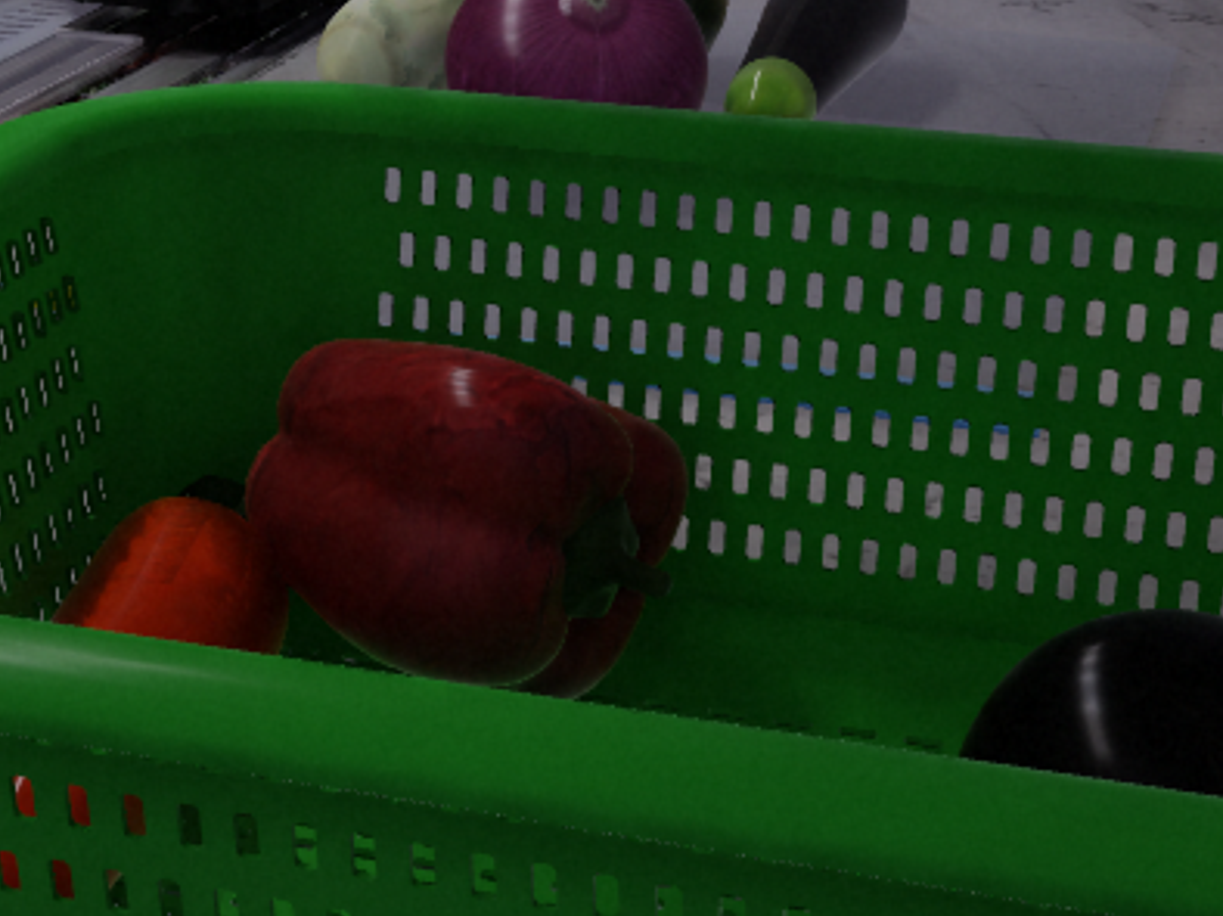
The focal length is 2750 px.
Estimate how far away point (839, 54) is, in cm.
85.3
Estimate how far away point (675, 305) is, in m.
0.51
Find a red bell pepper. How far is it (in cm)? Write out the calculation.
Position in the image: (519, 551)
Opposite edges: (267, 440), (663, 596)
Span in the image = √((663 - 267)² + (596 - 440)²) = 426 px
True span ≈ 7.7 cm
Depth = focal length × true span / span in the image = 2750 × 7.7 / 426 = 49.7 cm
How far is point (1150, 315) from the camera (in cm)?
48.1
